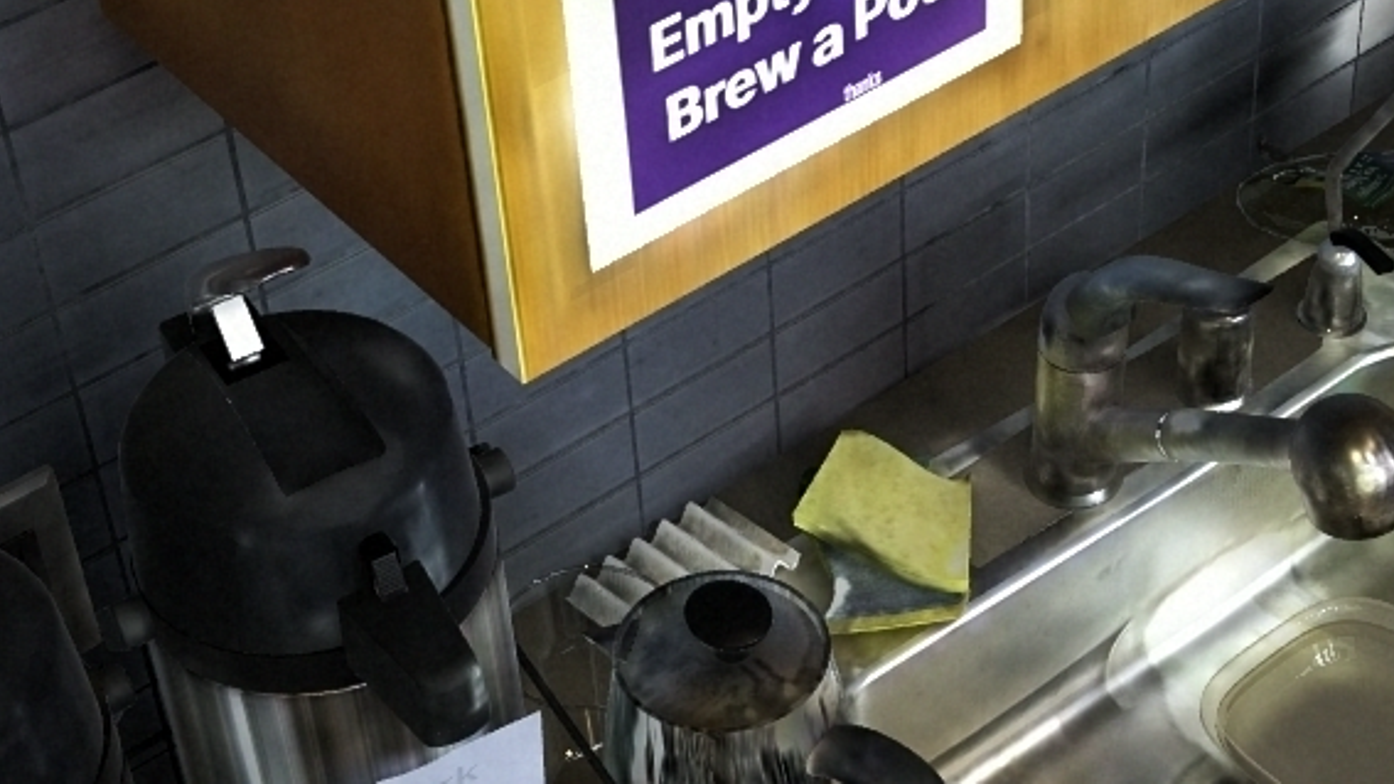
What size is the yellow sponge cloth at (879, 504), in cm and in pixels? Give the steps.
True size ≈ 9.1 cm
Edge pixels: (814, 479), (968, 539)
Size in the image = √((968 − 814)² + (539 − 479)²) = 165 px
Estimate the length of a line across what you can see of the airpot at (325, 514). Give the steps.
True size ≈ 14.7 cm
Edge pixels: (126, 514), (494, 514)
Size in the image = 494 − 126 = 368 px
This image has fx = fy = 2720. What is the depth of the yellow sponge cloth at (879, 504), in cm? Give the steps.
Distance = focal length × true size ÷ size in the image = 2720 × 9.1 ÷ 165 = 150.0 cm
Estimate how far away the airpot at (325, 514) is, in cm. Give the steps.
Distance = focal length × true size ÷ size in the image = 2720 × 14.7 ÷ 368 = 108.7 cm
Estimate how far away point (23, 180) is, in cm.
114.5
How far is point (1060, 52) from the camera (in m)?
1.027
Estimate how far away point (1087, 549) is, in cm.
149.9
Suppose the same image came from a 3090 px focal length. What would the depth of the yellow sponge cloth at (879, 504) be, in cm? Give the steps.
Distance = focal length × true size ÷ size in the image = 3090 × 9.1 ÷ 165 = 170.4 cm
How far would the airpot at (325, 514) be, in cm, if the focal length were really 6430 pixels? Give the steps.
Distance = focal length × true size ÷ size in the image = 6430 × 14.7 ÷ 368 = 256.9 cm
